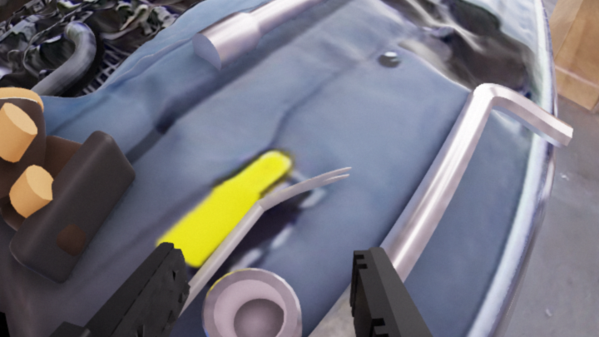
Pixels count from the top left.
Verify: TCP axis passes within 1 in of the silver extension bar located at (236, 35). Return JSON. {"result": false}
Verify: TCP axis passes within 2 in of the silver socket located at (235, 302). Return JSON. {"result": true}
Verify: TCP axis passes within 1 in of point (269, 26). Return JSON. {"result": false}
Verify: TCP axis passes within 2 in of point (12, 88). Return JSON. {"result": false}
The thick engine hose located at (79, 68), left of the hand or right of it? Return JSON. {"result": "left"}
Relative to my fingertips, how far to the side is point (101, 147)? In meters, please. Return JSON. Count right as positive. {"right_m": -0.061}
